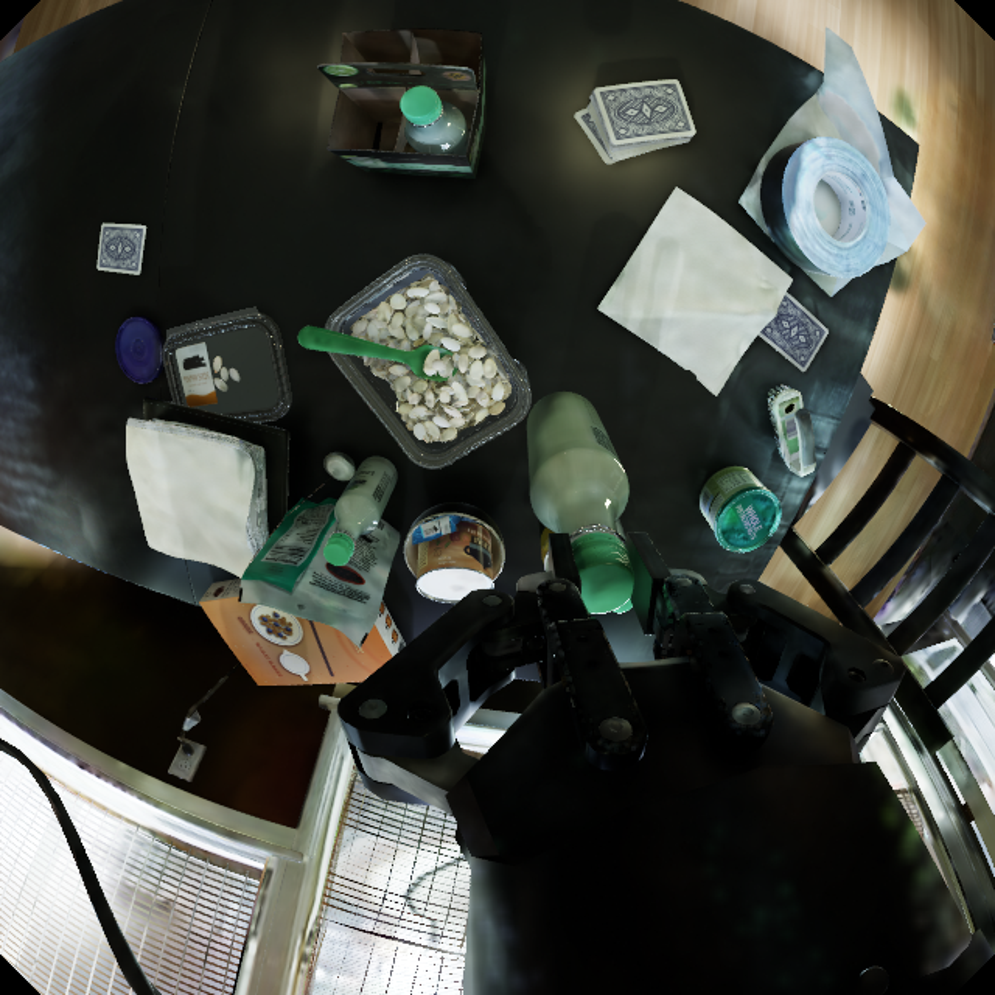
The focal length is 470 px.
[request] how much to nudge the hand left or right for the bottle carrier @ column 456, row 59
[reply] 81mm left
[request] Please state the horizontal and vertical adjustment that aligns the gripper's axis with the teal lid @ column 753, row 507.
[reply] 246mm right, then 94mm down
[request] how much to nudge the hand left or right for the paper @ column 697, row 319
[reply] 162mm right
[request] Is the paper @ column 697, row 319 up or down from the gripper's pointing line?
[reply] Up
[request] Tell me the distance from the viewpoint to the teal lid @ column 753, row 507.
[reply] 478mm
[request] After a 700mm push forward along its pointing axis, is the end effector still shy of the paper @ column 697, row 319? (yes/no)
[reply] No
